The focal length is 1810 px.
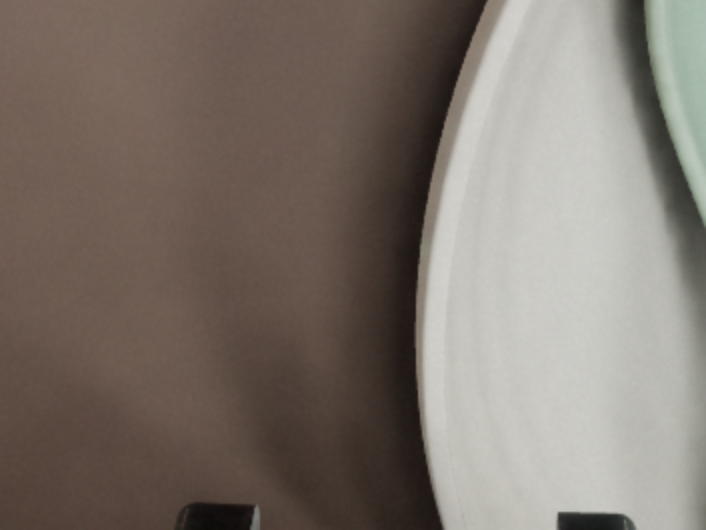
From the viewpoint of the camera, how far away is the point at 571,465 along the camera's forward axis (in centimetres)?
25.4

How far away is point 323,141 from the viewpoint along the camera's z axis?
0.23 m

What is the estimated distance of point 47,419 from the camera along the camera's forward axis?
0.757ft

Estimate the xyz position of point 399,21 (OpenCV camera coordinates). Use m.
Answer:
(0.006, -0.030, 0.225)

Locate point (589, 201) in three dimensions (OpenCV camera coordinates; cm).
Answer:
(3.1, -0.8, 23.8)

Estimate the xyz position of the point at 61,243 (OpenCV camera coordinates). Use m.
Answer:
(-0.035, -0.003, 0.222)

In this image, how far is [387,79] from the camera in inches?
8.97

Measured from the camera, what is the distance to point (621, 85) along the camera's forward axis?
232mm

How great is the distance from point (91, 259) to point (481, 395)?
5.4 centimetres

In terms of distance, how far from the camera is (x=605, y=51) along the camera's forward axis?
229mm

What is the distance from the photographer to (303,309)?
23.7 cm

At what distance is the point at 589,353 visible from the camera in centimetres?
24.8

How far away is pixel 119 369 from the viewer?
0.23 m
